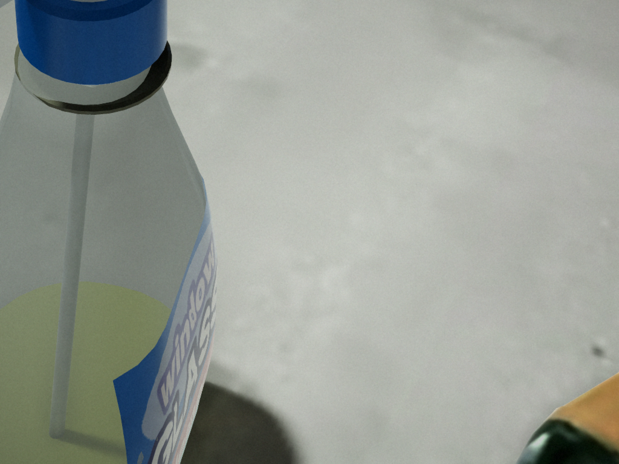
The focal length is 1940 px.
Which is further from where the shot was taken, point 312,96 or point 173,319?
point 312,96

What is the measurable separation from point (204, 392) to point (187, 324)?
8.7 centimetres

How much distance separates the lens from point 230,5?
651mm

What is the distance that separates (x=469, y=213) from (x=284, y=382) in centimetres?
8.8

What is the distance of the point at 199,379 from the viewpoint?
488 mm

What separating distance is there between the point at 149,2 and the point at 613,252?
9.43 inches

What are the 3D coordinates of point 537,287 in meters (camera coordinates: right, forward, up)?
(0.067, 0.572, -0.016)

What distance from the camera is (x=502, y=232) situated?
58.7cm

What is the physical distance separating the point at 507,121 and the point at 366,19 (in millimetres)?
64

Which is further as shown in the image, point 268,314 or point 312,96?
point 312,96

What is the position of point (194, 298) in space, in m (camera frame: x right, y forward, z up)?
(-0.027, 0.460, -0.016)

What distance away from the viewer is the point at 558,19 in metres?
0.654

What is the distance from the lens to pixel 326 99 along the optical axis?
0.622 meters

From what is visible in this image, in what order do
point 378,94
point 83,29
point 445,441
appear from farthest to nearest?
1. point 378,94
2. point 445,441
3. point 83,29

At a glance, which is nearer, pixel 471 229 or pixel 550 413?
pixel 550 413

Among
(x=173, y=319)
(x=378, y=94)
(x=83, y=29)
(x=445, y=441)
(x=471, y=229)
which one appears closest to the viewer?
(x=83, y=29)

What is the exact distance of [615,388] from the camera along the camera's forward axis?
526 millimetres

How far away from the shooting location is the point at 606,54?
0.644 m

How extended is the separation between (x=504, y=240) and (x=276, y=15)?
0.396 feet

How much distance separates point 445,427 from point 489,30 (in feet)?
0.548

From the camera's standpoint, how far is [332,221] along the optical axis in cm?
58.6

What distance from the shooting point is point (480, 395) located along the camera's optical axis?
544 mm

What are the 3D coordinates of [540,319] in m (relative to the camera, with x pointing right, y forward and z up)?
(0.067, 0.564, -0.026)
